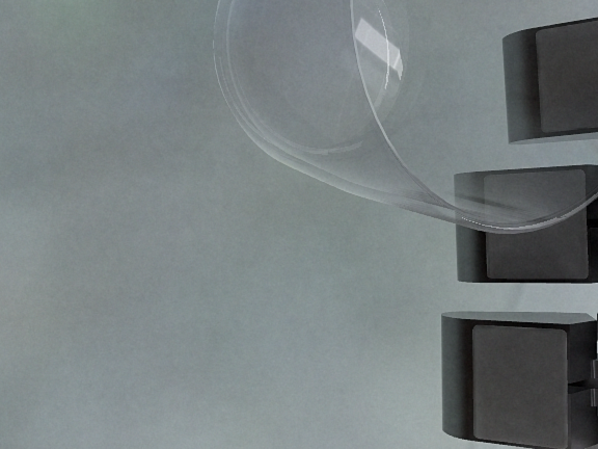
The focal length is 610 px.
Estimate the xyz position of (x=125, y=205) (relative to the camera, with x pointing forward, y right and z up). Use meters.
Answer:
(0.193, -0.056, 0.006)

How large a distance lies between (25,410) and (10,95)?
0.316 feet

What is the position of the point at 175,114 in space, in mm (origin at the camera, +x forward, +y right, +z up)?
(196, -40, 36)

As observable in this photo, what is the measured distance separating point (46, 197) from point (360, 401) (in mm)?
148

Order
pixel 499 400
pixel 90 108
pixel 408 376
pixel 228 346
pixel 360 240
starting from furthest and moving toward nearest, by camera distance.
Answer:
pixel 408 376 > pixel 360 240 > pixel 228 346 > pixel 90 108 > pixel 499 400

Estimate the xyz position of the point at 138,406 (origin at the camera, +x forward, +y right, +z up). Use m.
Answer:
(0.205, -0.055, -0.062)

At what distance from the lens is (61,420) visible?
0.633ft

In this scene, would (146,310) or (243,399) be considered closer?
(146,310)

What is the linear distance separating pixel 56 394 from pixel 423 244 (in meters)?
0.151

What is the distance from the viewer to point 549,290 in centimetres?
29.8

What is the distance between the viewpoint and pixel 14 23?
17.0 centimetres

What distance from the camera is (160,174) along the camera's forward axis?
0.197 meters

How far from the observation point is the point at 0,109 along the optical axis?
6.75 inches

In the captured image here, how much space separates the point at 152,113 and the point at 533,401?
0.136 metres

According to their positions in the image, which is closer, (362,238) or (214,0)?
(214,0)

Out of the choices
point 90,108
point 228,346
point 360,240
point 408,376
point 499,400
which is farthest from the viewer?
point 408,376

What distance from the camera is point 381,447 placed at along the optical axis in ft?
0.855

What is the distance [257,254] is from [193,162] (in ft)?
0.134

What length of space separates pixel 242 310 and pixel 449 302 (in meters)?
0.099

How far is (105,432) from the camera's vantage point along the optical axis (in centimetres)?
20.1

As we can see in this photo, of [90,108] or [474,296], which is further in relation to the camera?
[474,296]

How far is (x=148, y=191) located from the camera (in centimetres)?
19.6

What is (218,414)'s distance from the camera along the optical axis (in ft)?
0.723
